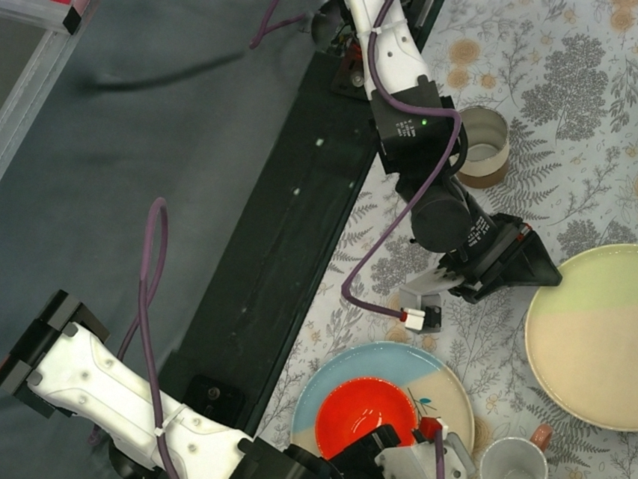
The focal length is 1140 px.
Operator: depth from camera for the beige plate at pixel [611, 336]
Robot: Roughly 4 ft.
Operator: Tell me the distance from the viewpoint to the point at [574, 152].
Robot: Roughly 5 ft.
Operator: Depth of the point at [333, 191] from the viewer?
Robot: Roughly 5 ft.
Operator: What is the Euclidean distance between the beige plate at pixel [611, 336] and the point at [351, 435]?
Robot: Roughly 1 ft.
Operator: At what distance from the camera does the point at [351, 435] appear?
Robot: Roughly 4 ft.
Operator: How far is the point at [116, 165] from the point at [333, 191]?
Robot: Roughly 1 ft.
